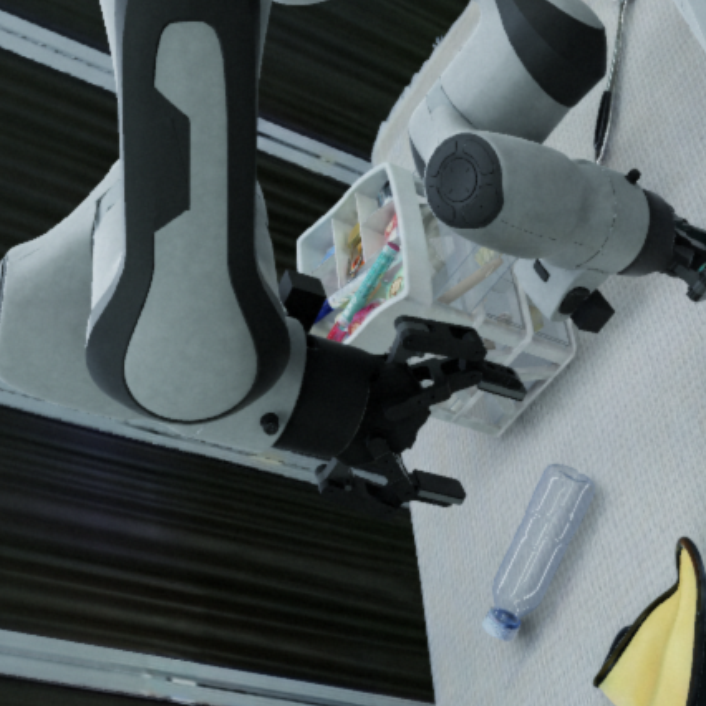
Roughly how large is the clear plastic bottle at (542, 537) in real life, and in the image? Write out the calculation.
Real span ≈ 17.2 cm
Opposite edges: (499, 624), (576, 469)
Span in pixels = √((576 − 499)² + (624 − 469)²) = 173 px
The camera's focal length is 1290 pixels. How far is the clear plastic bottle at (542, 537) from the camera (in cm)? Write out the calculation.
Depth = focal length × real span ÷ span in pixels = 1290 × 17.2 ÷ 173 = 128.3 cm
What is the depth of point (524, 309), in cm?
137.4
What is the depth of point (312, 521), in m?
2.154
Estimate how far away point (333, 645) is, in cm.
194.0
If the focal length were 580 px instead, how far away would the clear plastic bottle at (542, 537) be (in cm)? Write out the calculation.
Depth = focal length × real span ÷ span in pixels = 580 × 17.2 ÷ 173 = 57.7 cm
